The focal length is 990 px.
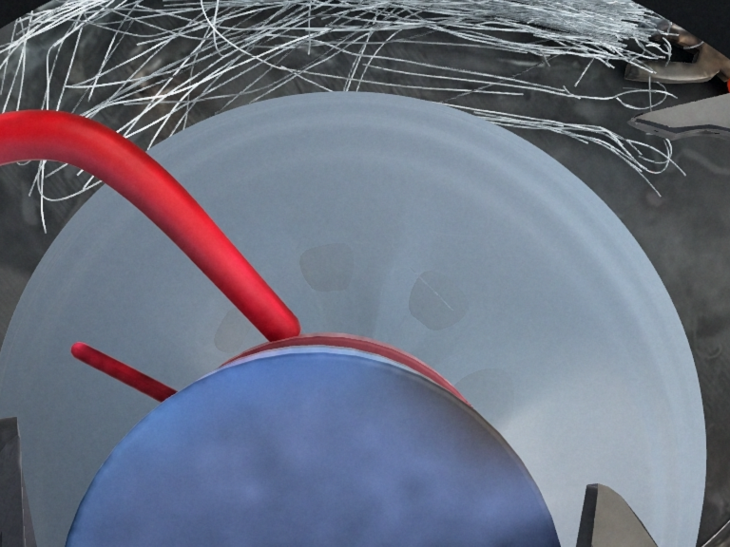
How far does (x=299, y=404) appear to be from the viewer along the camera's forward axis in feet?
0.406

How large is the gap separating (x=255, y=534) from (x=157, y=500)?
13 millimetres

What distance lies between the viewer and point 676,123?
0.371 meters

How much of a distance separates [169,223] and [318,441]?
5.9cm

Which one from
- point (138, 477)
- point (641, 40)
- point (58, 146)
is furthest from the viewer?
point (641, 40)

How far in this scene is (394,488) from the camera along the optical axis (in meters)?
0.124

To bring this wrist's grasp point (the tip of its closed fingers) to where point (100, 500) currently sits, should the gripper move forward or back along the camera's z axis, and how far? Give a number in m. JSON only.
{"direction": "back", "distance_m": 0.018}

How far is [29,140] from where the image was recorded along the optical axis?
0.160m

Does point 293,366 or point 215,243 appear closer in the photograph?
point 293,366

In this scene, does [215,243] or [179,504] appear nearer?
[179,504]

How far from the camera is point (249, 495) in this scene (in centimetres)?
12.3

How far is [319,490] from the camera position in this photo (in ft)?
0.405

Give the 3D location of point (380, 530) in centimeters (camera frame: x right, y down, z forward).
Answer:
(0.2, 3.2, 12.4)

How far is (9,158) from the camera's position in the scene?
16.3 cm

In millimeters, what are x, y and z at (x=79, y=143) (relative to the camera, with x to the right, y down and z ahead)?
(-47, -21, 161)

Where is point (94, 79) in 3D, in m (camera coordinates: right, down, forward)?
(-0.160, -0.115, 0.584)

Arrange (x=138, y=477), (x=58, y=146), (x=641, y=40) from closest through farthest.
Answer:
(x=138, y=477)
(x=58, y=146)
(x=641, y=40)

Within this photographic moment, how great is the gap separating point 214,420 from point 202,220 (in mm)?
55

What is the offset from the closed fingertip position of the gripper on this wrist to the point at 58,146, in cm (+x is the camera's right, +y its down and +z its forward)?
(-4.3, -5.1, 2.1)

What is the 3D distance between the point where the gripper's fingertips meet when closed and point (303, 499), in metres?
0.017

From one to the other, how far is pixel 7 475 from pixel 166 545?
2.5 cm

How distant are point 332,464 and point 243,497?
12 millimetres

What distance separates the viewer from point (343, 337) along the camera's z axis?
17.5 centimetres

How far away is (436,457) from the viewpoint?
12.4 centimetres

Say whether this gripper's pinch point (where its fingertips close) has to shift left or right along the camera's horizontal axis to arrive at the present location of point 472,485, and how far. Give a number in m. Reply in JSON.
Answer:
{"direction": "right", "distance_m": 0.020}

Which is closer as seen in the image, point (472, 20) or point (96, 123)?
point (96, 123)

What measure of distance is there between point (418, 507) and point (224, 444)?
25 mm
